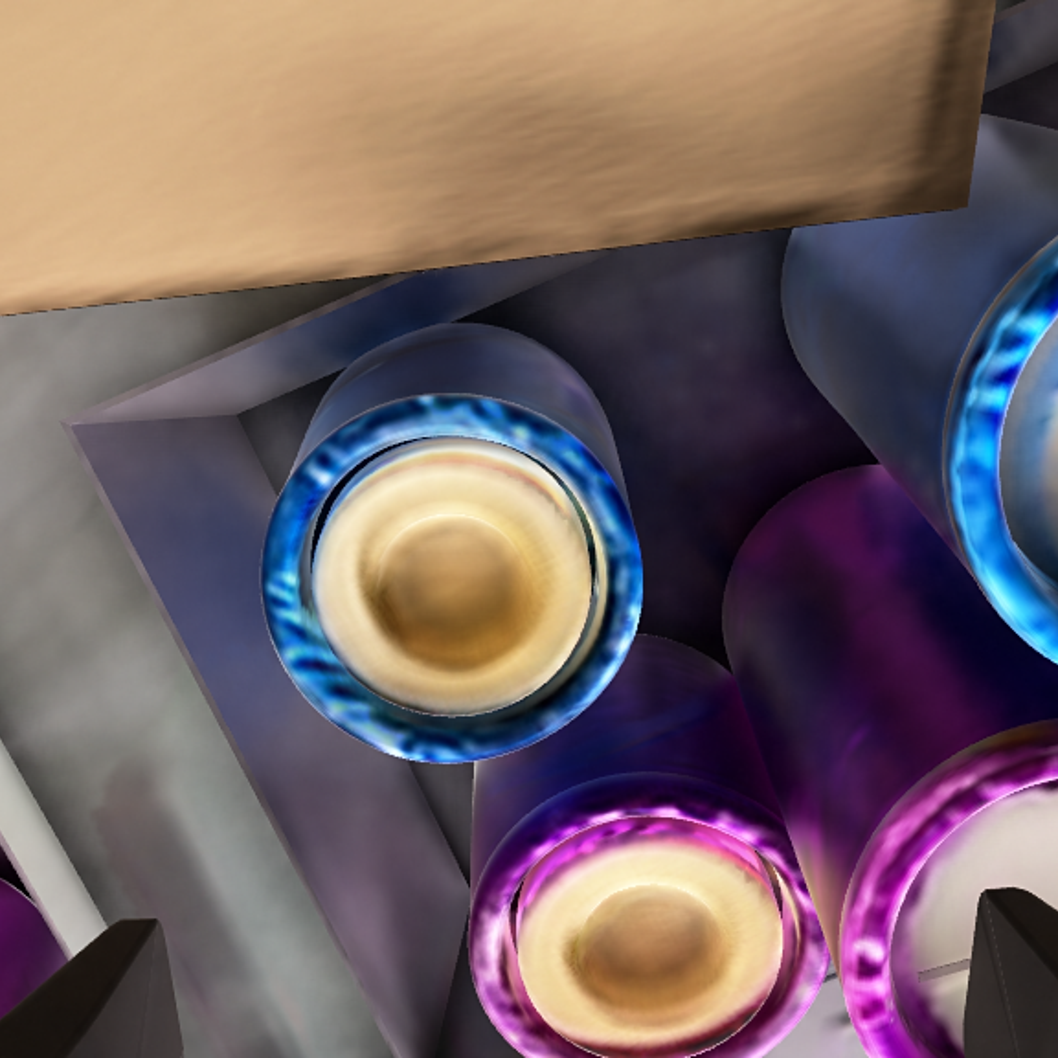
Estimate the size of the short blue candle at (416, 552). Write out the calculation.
Actual span ≈ 5.0 cm
Endpoints: (260, 592), (627, 500)
Apparent span = √((627 − 260)² + (592 − 500)²) = 378 px
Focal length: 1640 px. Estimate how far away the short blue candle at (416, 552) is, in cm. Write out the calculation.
Distance = focal length × actual span ÷ apparent span = 1640 × 5.0 ÷ 378 = 21.7 cm
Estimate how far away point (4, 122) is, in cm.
15.8
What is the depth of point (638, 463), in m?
0.27
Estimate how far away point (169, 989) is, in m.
0.11
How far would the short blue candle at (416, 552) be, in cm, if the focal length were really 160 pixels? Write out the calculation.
Distance = focal length × actual span ÷ apparent span = 160 × 5.0 ÷ 378 = 2.1 cm
